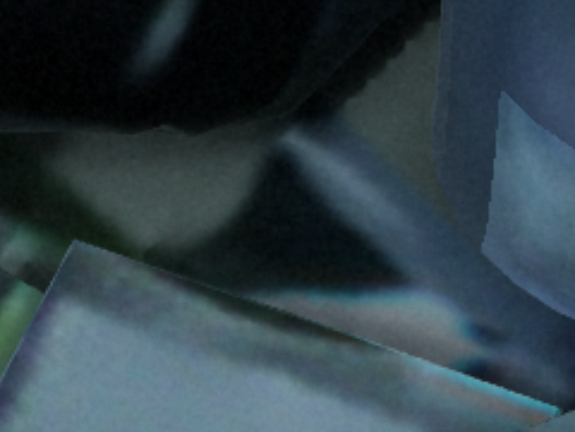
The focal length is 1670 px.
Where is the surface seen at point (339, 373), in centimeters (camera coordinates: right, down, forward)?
(0.5, 1.5, 15.8)

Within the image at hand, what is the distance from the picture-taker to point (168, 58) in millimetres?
168

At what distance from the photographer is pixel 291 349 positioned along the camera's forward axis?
16.0 centimetres

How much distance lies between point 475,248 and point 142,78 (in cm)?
4.3

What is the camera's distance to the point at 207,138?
197 mm

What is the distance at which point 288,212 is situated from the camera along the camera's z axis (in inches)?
7.45

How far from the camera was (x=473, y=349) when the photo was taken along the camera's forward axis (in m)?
0.176

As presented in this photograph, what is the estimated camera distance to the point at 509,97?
156 millimetres

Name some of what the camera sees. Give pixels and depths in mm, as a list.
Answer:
- black mouse (125, 8): 162 mm

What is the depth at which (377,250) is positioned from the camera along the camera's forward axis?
0.607ft

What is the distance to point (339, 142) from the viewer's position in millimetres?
196

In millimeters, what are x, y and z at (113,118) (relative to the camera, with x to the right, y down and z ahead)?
(-18, -10, 169)
